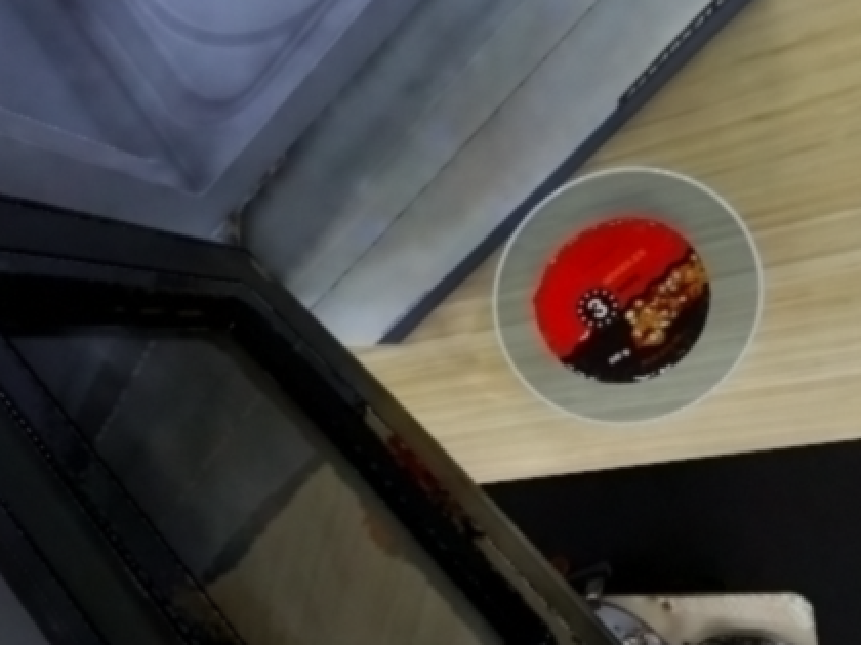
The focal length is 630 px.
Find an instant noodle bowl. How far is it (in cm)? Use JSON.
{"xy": [620, 322], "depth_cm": 54.2}
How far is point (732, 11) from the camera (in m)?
0.553
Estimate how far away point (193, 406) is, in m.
0.266
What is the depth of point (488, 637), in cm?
28.7
